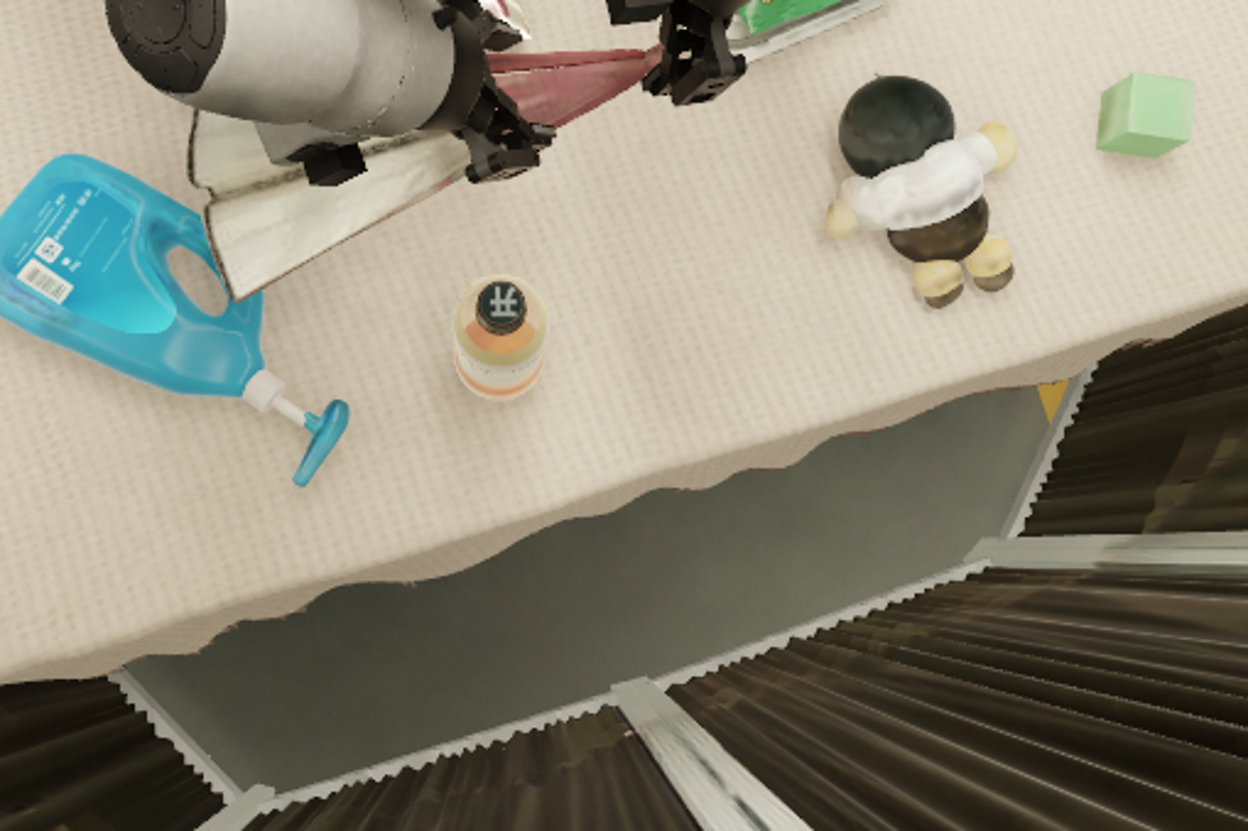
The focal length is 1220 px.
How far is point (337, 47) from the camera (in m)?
0.57
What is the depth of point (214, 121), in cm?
81.3
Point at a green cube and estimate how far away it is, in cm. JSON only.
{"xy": [1156, 126], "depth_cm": 97.0}
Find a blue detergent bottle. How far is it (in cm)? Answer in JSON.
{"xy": [52, 256], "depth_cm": 86.8}
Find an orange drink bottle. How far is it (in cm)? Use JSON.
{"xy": [484, 373], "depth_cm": 82.4}
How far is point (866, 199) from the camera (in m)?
0.95
